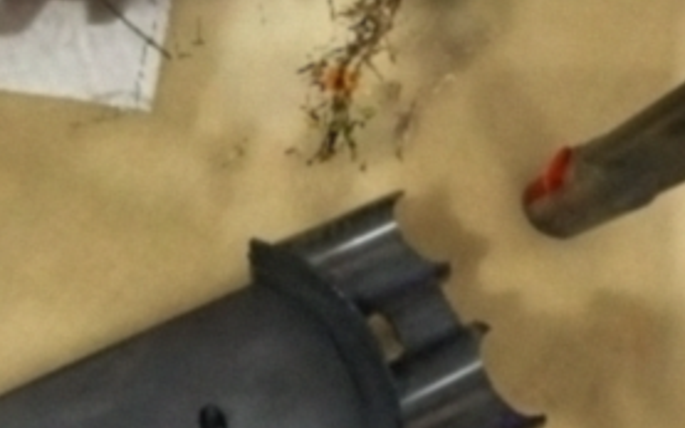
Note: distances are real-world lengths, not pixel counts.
Can you measure the spot at pixel 312,387 to the spot at pixel 671,166? Roughly is fine. Don't use digits.
Answer:
Six inches
Out of the spot at pixel 547,82 and the spot at pixel 218,295, which one is the farther away?
Answer:
The spot at pixel 547,82
How far is the spot at pixel 226,416 located from the spot at pixel 616,75? Roughly is fine. Don't use digits.
Answer:
Eleven inches
Tell me if the spot at pixel 616,75 is farther away than the spot at pixel 671,166. Answer yes or no.
Answer:
Yes
Depth to the spot at pixel 312,387, please. Roughly is fine. Don't use digits.
Answer:
Eleven inches
So how far is the spot at pixel 547,82 from the spot at pixel 139,238? Roughly is fine. Don't use digits.
Answer:
Nine inches
the depth at the spot at pixel 139,238? Roughly is fine. Don't use digits.
Answer:
Eleven inches
distance from camera to the spot at pixel 226,416? Roughly is fine. Don't use digits.
Answer:
Ten inches
